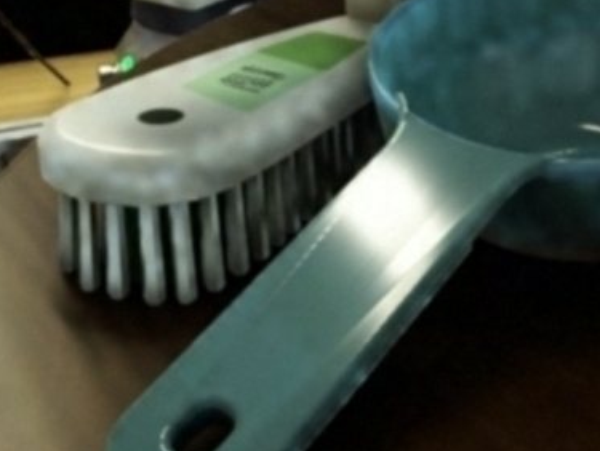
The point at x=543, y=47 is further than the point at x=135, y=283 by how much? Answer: It's 1.6 inches farther away.
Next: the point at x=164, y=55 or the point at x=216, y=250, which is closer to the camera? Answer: The point at x=216, y=250 is the nearer one.
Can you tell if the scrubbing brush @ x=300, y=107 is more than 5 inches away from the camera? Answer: yes
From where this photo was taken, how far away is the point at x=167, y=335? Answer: Around 6.5 inches.
